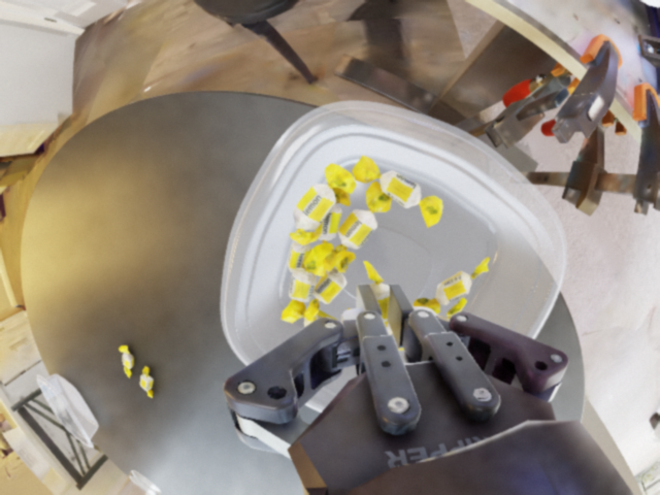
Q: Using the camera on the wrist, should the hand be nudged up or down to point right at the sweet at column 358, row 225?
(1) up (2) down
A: (1)
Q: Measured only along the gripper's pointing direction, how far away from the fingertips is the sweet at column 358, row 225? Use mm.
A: 7 mm.
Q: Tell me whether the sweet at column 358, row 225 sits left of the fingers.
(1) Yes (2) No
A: (1)
